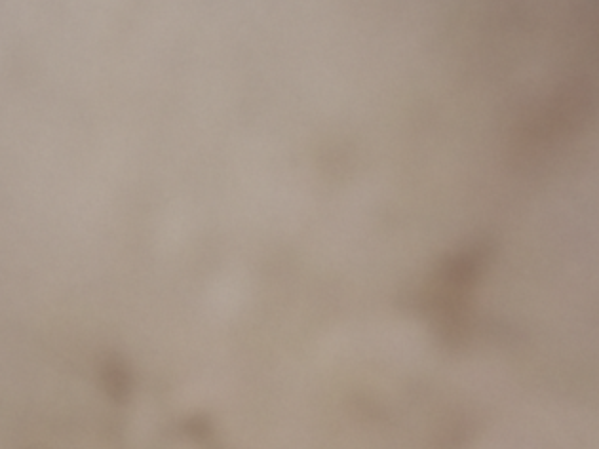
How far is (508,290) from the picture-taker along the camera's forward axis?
141 millimetres

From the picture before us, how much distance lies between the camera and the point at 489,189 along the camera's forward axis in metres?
0.141

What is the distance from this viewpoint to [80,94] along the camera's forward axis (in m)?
0.143

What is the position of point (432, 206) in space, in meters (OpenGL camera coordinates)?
(0.027, 0.004, -0.141)

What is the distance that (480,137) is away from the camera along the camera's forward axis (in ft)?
0.464

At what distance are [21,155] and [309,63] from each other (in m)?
0.065

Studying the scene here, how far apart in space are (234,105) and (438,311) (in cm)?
6.1

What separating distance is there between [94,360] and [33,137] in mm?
50

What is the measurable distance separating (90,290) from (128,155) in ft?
0.100

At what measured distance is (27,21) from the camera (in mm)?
144

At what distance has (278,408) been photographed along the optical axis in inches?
5.55

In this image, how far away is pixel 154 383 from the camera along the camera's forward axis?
0.465 ft

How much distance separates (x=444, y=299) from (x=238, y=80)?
0.063m

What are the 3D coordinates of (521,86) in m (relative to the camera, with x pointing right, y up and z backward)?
(0.045, 0.028, -0.141)

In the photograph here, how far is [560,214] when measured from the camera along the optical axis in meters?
0.141

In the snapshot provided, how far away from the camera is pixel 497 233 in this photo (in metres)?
0.141

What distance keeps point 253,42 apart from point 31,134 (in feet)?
0.171

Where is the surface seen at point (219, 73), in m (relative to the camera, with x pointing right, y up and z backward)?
(-0.017, 0.032, -0.143)
